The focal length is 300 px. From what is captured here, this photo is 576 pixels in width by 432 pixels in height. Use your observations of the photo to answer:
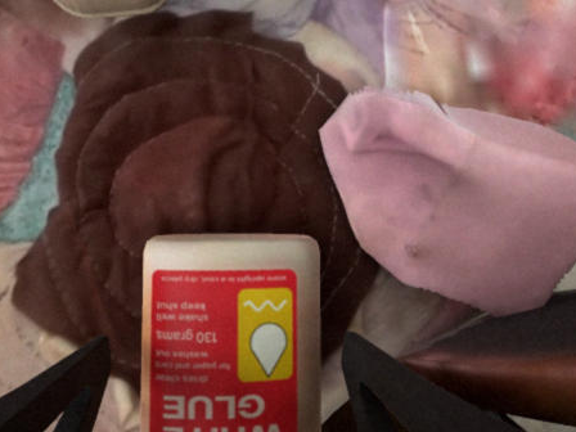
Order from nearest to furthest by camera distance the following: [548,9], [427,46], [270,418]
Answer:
[270,418] → [427,46] → [548,9]

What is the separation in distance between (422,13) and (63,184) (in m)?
0.208

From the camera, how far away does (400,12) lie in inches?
6.80

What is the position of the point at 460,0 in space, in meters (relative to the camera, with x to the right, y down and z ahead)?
(0.096, -0.127, 0.185)

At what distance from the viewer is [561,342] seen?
0.093 metres

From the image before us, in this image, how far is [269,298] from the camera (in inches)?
3.95

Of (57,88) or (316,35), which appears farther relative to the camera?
(316,35)

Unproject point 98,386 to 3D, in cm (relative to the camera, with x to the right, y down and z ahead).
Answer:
(-6.1, 5.3, 9.0)

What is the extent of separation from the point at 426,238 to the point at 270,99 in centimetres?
9.6

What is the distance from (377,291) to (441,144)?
0.073m

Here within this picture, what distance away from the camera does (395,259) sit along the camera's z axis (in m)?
0.152

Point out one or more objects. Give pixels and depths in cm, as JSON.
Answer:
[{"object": "white glue bottle", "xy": [265, 412], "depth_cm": 10.1}]

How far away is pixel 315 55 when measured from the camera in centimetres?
15.5

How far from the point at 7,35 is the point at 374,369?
0.630ft

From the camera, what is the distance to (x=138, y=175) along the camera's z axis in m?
0.117

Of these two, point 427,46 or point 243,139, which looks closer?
point 243,139

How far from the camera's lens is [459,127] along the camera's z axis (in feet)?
0.419

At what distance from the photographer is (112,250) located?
122mm
